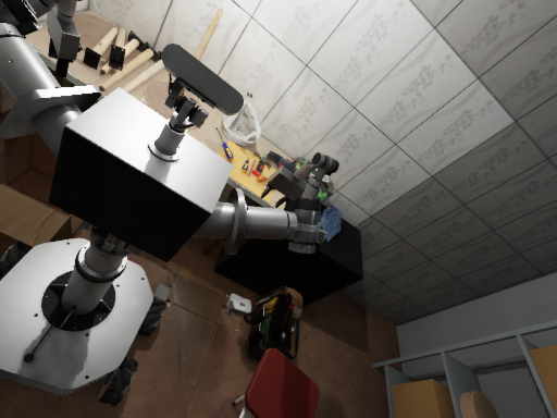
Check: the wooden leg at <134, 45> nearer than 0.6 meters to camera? no
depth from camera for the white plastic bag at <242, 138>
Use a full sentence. From where the picture was taken, the white plastic bag at <242, 138> is about 1.46 meters away.
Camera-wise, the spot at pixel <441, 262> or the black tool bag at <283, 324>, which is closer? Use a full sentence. The spot at pixel <441, 262> and the black tool bag at <283, 324> differ in depth, and the closer of them is the black tool bag at <283, 324>.
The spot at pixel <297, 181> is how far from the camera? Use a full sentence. Along the camera's viewing axis, the spot at pixel <297, 181> is 1.13 meters out.
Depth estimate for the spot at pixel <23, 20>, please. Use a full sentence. In camera coordinates, the spot at pixel <23, 20> has a depth of 0.57 meters.
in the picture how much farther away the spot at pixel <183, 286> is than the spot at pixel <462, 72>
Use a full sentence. Compared with the spot at pixel <462, 72>, the spot at pixel <183, 286> is farther from the lens by 0.48 meters.
